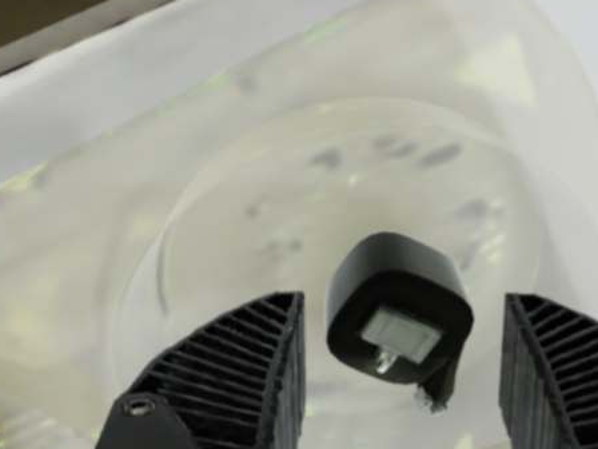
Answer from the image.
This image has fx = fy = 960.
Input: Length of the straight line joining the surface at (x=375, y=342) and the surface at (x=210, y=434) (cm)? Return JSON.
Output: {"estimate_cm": 6.8}
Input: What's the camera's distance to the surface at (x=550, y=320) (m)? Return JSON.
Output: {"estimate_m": 0.180}
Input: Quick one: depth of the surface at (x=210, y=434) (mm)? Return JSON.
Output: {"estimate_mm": 153}
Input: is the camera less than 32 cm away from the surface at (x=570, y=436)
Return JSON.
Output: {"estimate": true}
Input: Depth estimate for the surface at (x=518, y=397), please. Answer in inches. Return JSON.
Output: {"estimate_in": 7.0}
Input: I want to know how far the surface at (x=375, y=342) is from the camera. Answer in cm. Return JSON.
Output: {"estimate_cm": 21.3}
